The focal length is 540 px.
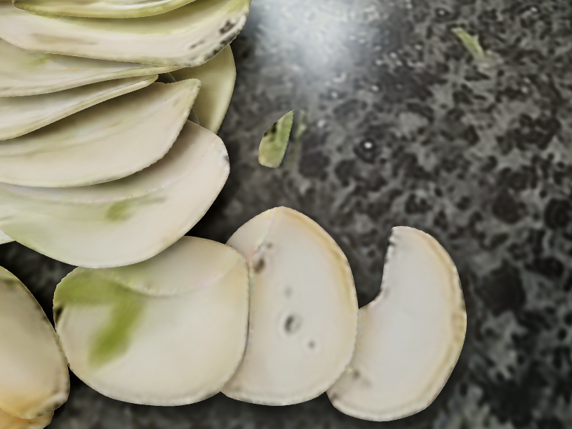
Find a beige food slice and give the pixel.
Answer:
(26, 345)

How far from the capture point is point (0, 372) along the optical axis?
0.429 feet

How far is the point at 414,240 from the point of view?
0.495ft

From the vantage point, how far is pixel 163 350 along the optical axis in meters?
0.137

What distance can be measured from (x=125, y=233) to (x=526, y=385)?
10.9 centimetres

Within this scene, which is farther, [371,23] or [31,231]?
[371,23]

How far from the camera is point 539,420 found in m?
0.138

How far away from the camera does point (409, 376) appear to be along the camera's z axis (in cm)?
13.8

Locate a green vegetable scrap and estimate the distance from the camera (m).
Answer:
[272,156], 0.163 m

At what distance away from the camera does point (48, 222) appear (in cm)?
13.1

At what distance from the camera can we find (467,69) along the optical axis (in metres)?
0.176

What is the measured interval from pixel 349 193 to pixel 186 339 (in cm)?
6.2

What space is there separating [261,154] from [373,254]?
0.045m

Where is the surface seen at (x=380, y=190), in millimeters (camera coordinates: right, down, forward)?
(28, -7, 161)

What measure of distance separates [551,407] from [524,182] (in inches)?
2.48

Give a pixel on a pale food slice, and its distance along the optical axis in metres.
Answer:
(153, 348), 0.138 metres

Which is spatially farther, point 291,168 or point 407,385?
point 291,168

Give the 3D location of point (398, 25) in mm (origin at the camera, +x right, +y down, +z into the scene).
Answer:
(39, -65, 183)

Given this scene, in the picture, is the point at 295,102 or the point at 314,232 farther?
the point at 295,102

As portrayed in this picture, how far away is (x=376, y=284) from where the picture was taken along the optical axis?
0.495 feet
